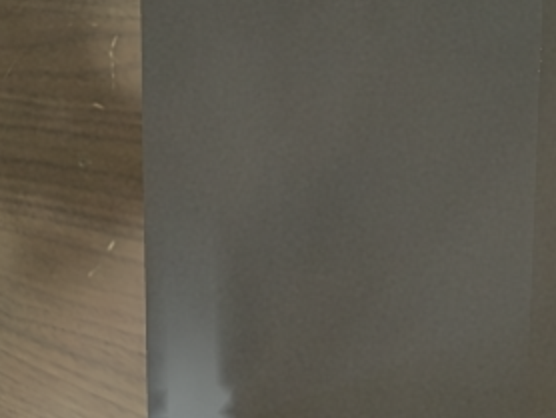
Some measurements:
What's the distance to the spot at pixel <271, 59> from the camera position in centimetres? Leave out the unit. 15.2
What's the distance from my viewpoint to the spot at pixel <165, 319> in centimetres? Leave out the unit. 14.8
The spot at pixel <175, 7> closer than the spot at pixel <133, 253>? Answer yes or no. yes
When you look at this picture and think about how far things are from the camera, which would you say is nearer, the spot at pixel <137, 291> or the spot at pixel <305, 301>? spot at pixel <305, 301>
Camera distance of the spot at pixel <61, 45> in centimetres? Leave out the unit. 50.5
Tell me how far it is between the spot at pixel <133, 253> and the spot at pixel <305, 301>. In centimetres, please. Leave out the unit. 32.8
